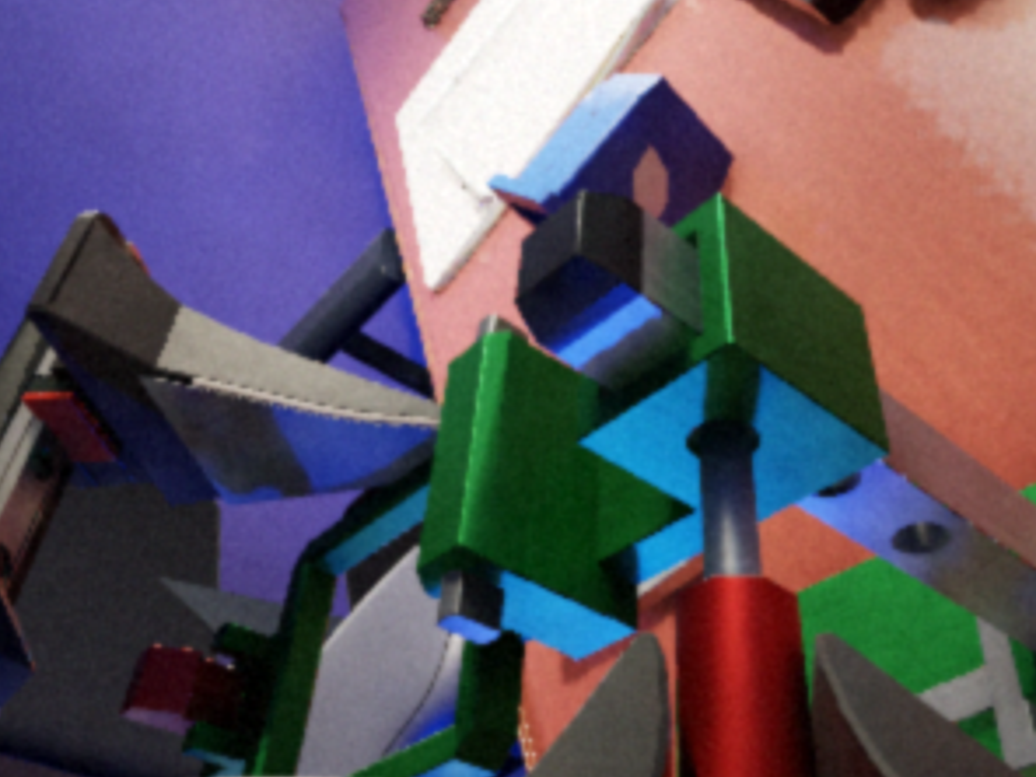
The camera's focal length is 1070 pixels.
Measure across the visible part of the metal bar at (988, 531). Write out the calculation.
True size ≈ 1.9 cm
Opposite edges: (944, 594), (1018, 491)
Size in pixels = √((1018 - 944)² + (594 - 491)²) = 127 px
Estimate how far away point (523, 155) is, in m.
0.605
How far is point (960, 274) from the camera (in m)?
0.319
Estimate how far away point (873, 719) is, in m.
0.083
